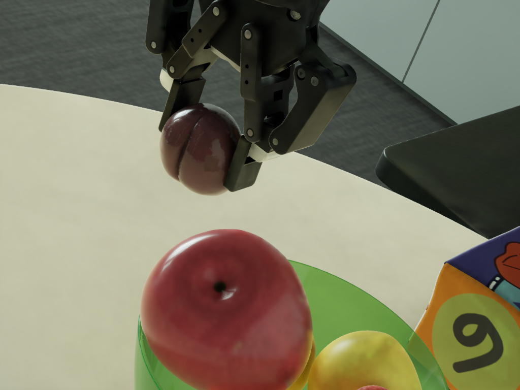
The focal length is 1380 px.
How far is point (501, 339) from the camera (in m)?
0.76
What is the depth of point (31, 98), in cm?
90.3
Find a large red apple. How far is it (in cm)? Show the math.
Position in the image: (218, 307)
Endpoints: (139, 309), (310, 309)
Size in the image = 310 - 139 = 171 px
Real size ≈ 7.5 cm
Distance = focal length × real size / size in the image = 1380 × 7.5 / 171 = 60.5 cm
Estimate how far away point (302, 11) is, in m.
0.73
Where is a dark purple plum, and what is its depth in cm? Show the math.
Position in the image: (190, 161)
Endpoints: (188, 190), (208, 103)
Size in the image = √((208 - 188)² + (190 - 103)²) = 89 px
Real size ≈ 5.2 cm
Distance = focal length × real size / size in the image = 1380 × 5.2 / 89 = 80.6 cm
